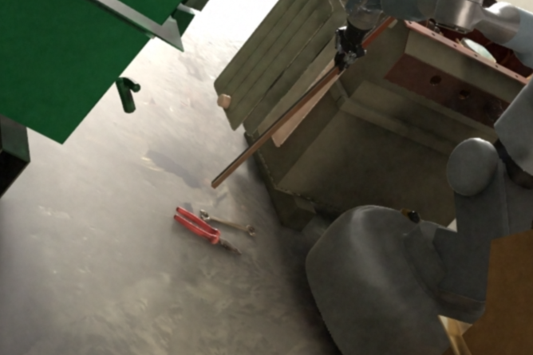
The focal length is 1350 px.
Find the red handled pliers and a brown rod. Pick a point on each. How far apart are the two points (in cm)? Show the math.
Red handled pliers: at (214, 240), depth ≈ 337.4 cm
Brown rod: at (303, 99), depth ≈ 338.3 cm
Gap in the image plane ≈ 41.9 cm
Depth gap = 338.3 − 337.4 = 0.9 cm
Distance = √(gap in the image plane² + depth gap²) = √(41.9² + 0.9²) = 41.9 cm
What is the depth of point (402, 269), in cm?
334.1
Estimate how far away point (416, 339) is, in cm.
321.1
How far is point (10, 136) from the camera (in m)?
2.908
